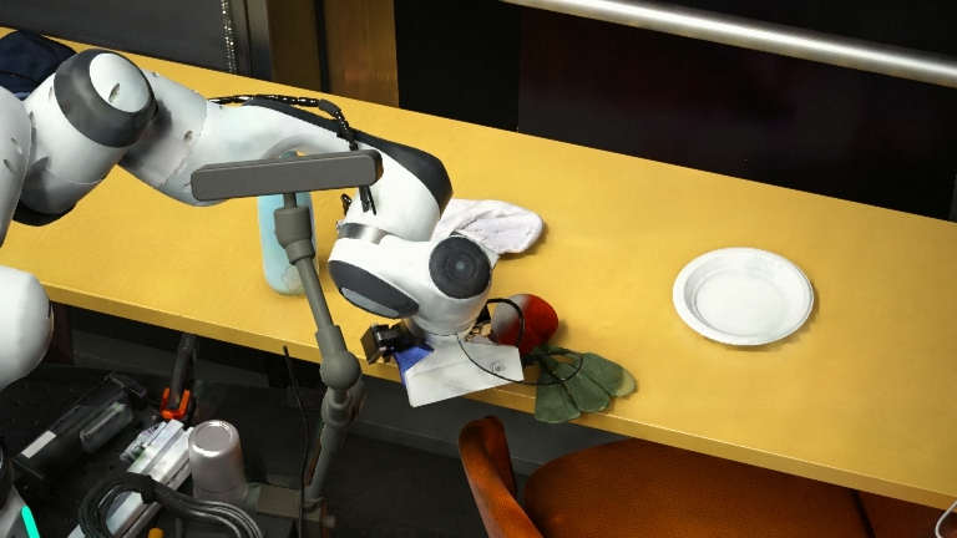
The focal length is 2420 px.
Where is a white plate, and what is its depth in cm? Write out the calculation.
Position in the image: (715, 309)
Endpoints: (672, 296), (813, 296)
Apparent span = 813 − 672 = 141 px
Physical span ≈ 17.2 cm
Depth = focal length × physical span / apparent span = 2420 × 17.2 / 141 = 295.2 cm
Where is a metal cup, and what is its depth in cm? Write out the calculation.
Position in the image: (211, 472)
Endpoints: (190, 466), (242, 460)
Apparent span = √((242 − 190)² + (466 − 460)²) = 52 px
Physical span ≈ 5.4 cm
Depth = focal length × physical span / apparent span = 2420 × 5.4 / 52 = 251.3 cm
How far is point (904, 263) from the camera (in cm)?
302.3
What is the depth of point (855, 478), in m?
2.78
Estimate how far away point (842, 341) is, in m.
2.92
